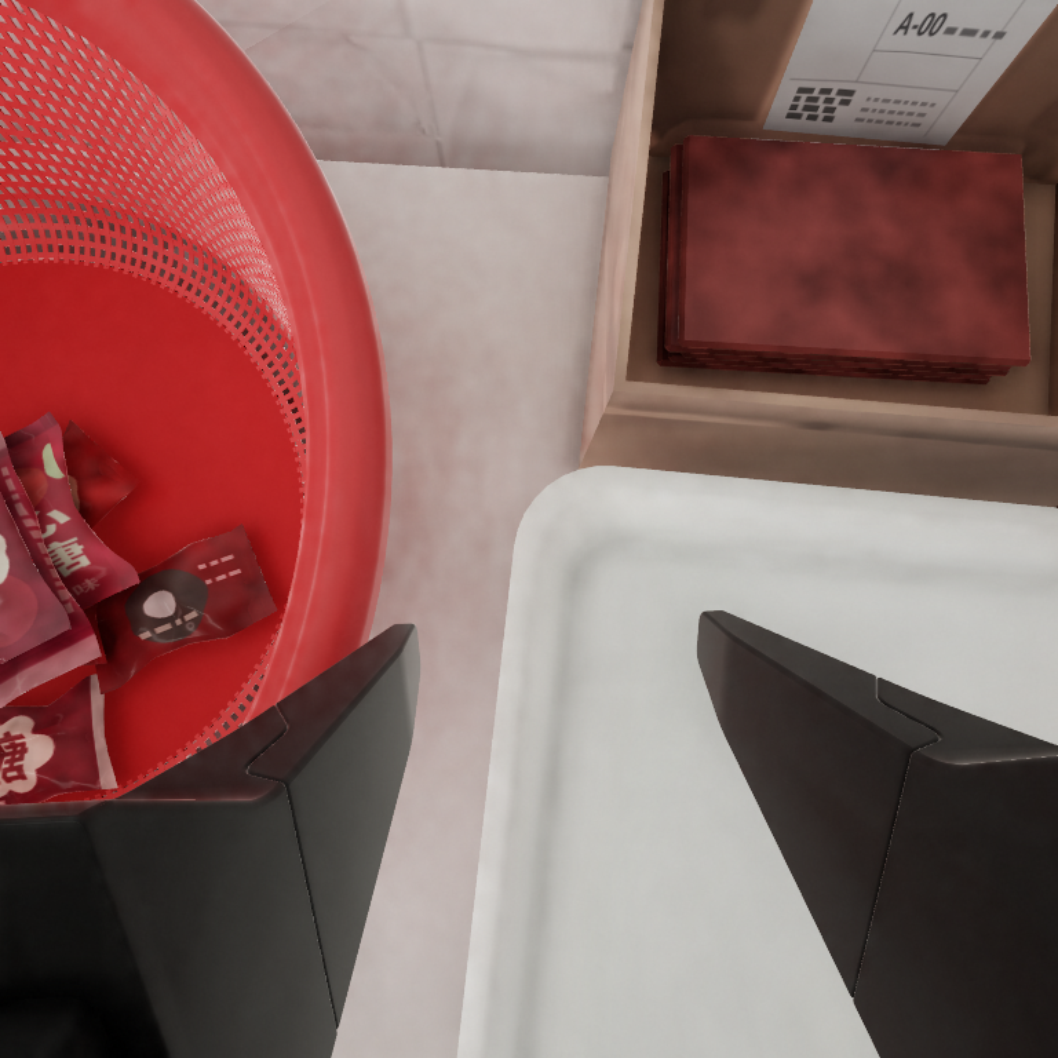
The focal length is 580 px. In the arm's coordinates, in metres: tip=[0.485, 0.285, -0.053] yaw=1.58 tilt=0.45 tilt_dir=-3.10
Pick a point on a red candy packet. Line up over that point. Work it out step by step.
Red candy packet: pixel (222, 606)
Going straight down, the gripper lands at: (549, 629)
Gap right in the image ≈ -0.124 m
Gap up in the image ≈ 0.009 m
Image right, in the arm's axes = (cos(yaw), sin(yaw)) = (cos(1.58), sin(1.58)) = (-0.009, 1.000)
Image up, in the arm's axes = (-sin(yaw), cos(yaw)) = (-1.000, -0.009)
Move = gap right × image right + gap up × image up = -0.124 × (-0.009, 1.000) + 0.009 × (-1.000, -0.009) = (-0.008, -0.124) m
Goal = tip + move = (0.485, 0.285) + (-0.008, -0.124) = (0.477, 0.161) m
Distance to move = √((-0.008)² + (-0.124)²) = 0.124 m
Lined up to begin with (within 0.02 m)? 0.124 ≥ 0.02, so no
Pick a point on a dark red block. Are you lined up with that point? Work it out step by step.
Dark red block: pixel (813, 273)
Going straight down, the gripper lands at: (549, 629)
Gap right in the image ≈ 0.115 m
Gap up in the image ≈ 0.132 m
Image right, in the arm's axes = (cos(yaw), sin(yaw)) = (cos(1.58), sin(1.58)) = (-0.009, 1.000)
Image up, in the arm's axes = (-sin(yaw), cos(yaw)) = (-1.000, -0.009)
Move = gap right × image right + gap up × image up = 0.115 × (-0.009, 1.000) + 0.132 × (-1.000, -0.009) = (-0.133, 0.114) m
Goal = tip + move = (0.485, 0.285) + (-0.133, 0.114) = (0.352, 0.399) m
Distance to move = √((-0.133)² + 0.114²) = 0.175 m
Lined up (within 0.02 m)? 0.175 ≥ 0.02, so no
